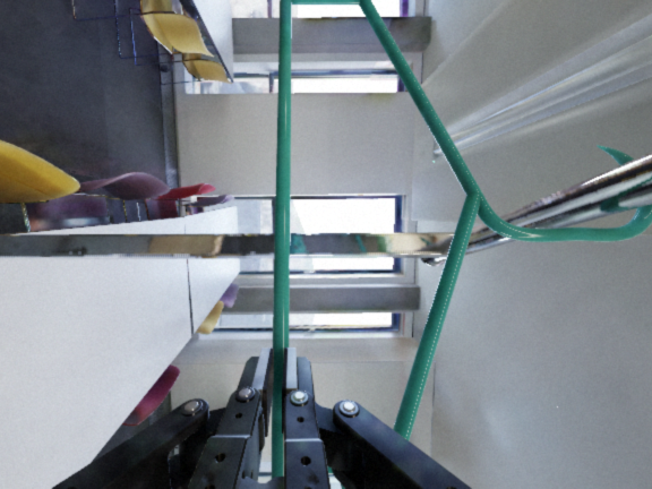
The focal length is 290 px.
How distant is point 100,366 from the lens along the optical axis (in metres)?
0.885

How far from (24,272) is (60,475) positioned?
58.7cm

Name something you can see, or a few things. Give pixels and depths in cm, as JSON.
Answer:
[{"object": "silver clothes rail", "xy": [173, 242], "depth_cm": 29.6}, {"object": "green coat hanger", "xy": [420, 372], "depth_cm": 15.7}, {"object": "yellow chair", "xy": [13, 169], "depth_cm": 65.7}]

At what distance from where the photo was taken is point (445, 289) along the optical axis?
0.551 feet

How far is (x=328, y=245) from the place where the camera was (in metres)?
0.314

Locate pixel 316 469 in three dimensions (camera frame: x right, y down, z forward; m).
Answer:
(-0.003, 0.060, 0.077)

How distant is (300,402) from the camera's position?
0.349 ft

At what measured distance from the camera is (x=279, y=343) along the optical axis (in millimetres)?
151

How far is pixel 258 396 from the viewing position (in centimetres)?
10.7

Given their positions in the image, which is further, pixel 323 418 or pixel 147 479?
pixel 323 418

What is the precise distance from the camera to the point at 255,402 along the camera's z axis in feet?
0.342

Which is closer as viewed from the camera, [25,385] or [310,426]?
[310,426]

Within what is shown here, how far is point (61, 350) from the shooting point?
73.0 centimetres

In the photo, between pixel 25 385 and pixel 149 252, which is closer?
pixel 149 252

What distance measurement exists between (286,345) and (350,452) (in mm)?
62

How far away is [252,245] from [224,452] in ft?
0.787

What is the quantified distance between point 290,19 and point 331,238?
19.3 centimetres

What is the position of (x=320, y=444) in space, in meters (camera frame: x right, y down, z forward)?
(-0.002, 0.059, 0.085)
